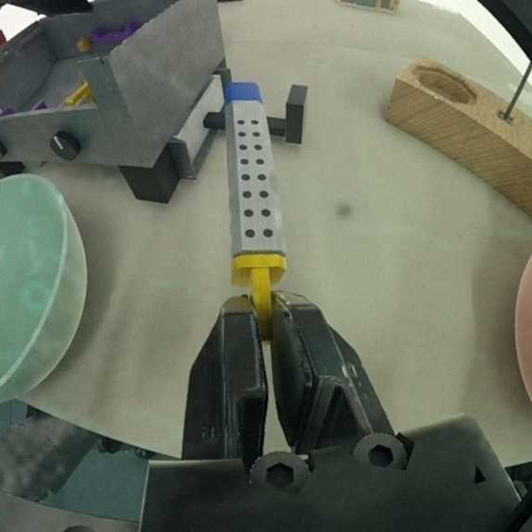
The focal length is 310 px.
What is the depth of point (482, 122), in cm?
14.8
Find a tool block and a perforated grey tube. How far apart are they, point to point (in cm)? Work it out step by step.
Tool block: pixel (456, 118), depth ~ 16.0 cm
Perforated grey tube: pixel (257, 188), depth ~ 10.3 cm
Difference across the image ~ 16.6 cm
Depth difference = 16.0 - 10.3 = 5.7 cm
Straight-line distance = sqrt(difference across the image**2 + depth difference**2) = sqrt(16.6**2 + 5.7**2) = 17.6 cm
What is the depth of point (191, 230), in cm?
18.1
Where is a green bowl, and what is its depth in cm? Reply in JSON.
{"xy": [1, 333], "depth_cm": 15.9}
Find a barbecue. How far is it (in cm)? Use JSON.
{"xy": [154, 54], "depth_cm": 13.0}
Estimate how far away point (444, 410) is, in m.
0.12
